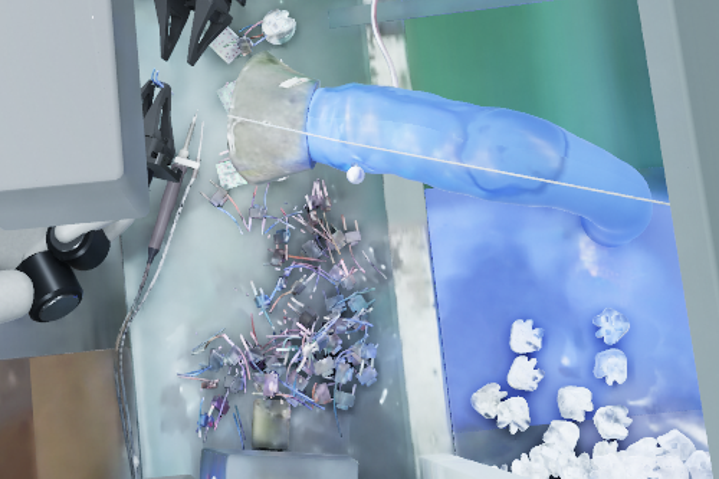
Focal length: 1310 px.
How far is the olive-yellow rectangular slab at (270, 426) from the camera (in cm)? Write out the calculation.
Real size ≈ 5.7 cm
Edges: (269, 448), (272, 400)
Size in pixels = √((272 - 269)² + (448 - 400)²) = 48 px
Distance from the camera = focal length · real size / size in pixels = 1310 · 5.7 / 48 = 155.6 cm
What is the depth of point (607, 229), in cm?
150.7
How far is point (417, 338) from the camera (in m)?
1.609
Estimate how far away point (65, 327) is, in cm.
236.4
